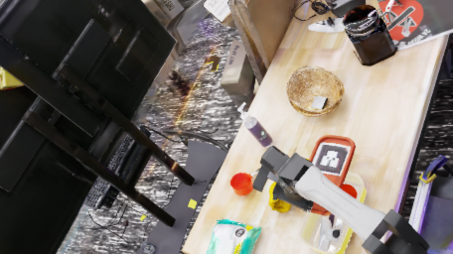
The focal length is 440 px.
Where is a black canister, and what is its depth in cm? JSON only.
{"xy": [371, 37], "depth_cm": 143.5}
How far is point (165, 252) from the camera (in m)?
2.435
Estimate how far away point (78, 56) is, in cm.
209.3
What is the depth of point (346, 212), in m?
0.867
